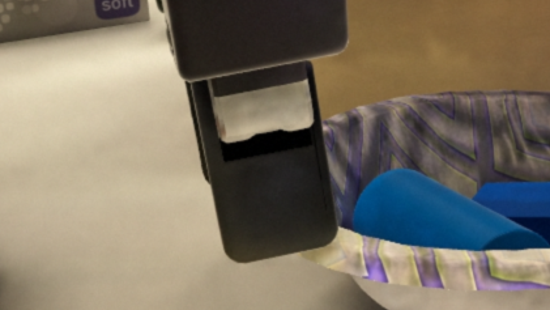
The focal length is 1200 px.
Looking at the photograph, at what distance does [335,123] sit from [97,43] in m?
0.357

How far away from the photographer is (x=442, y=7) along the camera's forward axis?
0.451 meters

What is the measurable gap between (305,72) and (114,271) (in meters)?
0.188

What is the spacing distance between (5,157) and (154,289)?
6.46 inches

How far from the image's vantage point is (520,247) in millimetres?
295

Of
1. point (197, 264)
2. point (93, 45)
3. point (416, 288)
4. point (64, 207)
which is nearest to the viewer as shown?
point (416, 288)

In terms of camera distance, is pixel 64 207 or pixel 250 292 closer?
pixel 250 292

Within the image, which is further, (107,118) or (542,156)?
(107,118)

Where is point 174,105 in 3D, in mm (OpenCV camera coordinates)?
(-47, -23, 557)

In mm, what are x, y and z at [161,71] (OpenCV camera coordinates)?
(-59, -43, 624)

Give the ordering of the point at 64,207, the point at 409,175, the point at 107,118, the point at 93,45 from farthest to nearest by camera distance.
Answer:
the point at 93,45
the point at 107,118
the point at 64,207
the point at 409,175

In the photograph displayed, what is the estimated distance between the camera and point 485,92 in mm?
392

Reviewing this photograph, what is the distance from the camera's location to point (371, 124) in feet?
1.231

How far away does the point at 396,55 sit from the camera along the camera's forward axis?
0.452 metres

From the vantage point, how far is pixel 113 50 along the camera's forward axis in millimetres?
681

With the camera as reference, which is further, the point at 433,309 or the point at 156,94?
the point at 156,94

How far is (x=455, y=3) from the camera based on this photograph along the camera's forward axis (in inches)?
17.78

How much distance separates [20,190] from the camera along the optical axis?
457mm

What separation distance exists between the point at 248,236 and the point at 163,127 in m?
0.305

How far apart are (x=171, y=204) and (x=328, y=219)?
0.210m

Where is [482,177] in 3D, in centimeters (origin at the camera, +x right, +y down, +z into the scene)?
(6.7, 0.7, 38.5)

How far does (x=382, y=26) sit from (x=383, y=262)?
0.621 ft

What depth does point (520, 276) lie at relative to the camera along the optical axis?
261 mm
